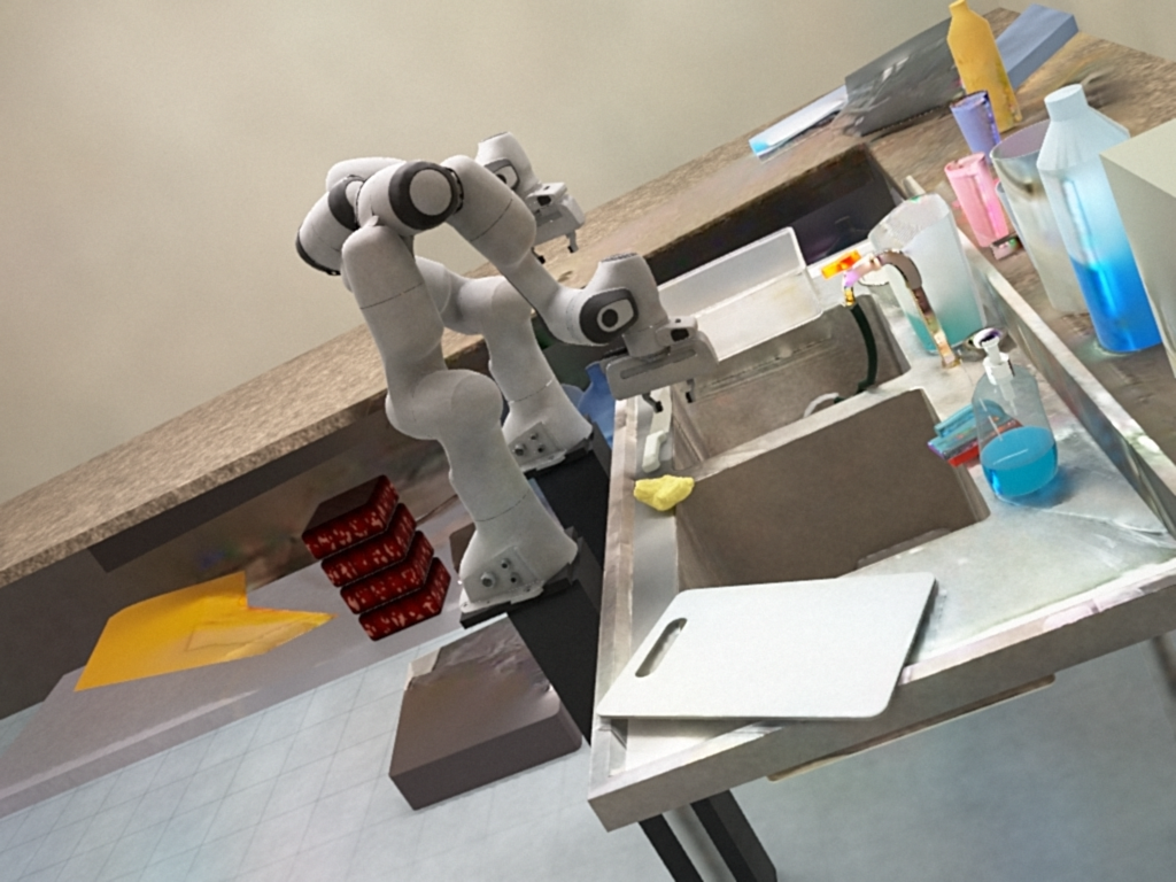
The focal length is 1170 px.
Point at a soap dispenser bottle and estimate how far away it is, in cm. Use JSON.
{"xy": [1034, 451], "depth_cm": 147.3}
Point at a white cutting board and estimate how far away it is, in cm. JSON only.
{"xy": [721, 672], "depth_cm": 146.5}
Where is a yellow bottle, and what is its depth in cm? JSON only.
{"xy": [965, 36], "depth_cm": 263.8}
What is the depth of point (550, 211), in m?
2.506
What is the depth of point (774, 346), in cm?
243.9
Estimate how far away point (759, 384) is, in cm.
247.5
